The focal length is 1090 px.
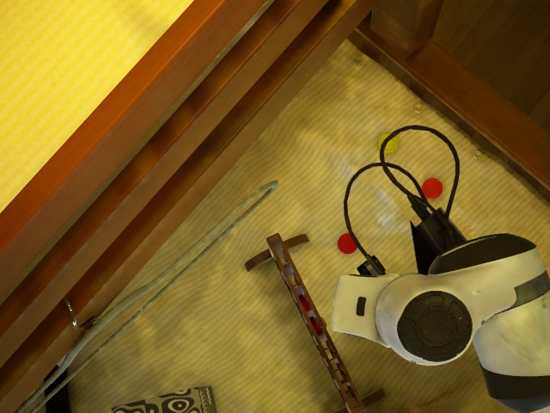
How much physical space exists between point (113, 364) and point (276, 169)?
1.288 ft

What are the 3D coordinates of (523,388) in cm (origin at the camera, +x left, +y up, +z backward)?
(-24.6, -18.0, -107.4)

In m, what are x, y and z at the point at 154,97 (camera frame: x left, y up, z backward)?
(0.080, 0.072, -0.720)

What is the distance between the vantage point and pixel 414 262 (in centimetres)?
166.3

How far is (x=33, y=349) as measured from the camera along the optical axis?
98.1cm

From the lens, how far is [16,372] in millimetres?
979

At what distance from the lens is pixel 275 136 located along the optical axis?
169.7 centimetres

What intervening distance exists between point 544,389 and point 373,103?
0.712 m

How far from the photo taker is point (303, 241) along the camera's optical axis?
1.655 m

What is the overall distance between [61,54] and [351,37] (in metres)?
1.800

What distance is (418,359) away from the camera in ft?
3.445

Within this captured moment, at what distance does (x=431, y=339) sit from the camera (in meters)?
1.040

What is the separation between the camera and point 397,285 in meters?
1.121

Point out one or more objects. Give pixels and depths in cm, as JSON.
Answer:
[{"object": "brown game rack", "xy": [288, 268], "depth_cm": 149.8}, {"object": "curved white tube", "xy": [98, 323], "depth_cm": 104.5}]

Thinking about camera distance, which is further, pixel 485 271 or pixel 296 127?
pixel 296 127

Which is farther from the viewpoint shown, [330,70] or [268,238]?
[330,70]

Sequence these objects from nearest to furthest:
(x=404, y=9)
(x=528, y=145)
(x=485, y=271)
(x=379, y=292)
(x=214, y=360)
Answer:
(x=485, y=271), (x=379, y=292), (x=404, y=9), (x=528, y=145), (x=214, y=360)

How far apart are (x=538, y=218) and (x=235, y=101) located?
86.9 cm
